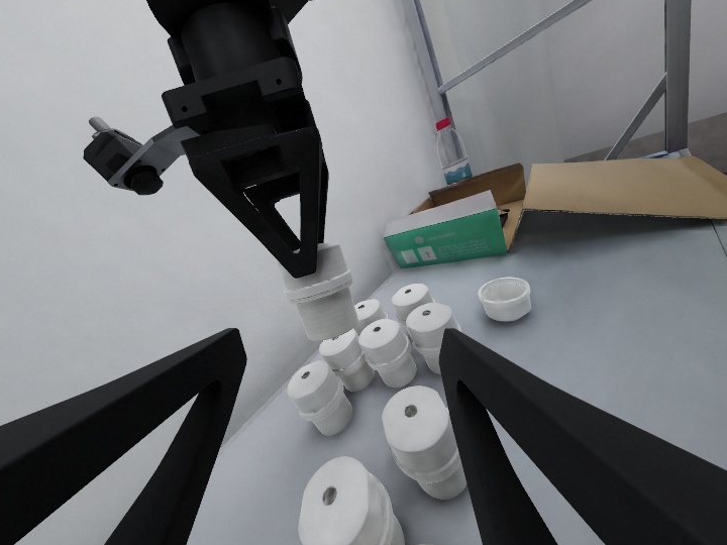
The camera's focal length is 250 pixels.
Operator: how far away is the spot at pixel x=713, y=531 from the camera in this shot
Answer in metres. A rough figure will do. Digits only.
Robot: 0.02
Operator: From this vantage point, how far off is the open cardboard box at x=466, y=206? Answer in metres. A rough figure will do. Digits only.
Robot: 0.39
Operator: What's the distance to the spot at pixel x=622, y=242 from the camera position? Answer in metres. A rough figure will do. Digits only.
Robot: 0.31
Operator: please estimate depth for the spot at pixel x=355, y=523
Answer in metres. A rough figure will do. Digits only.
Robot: 0.12
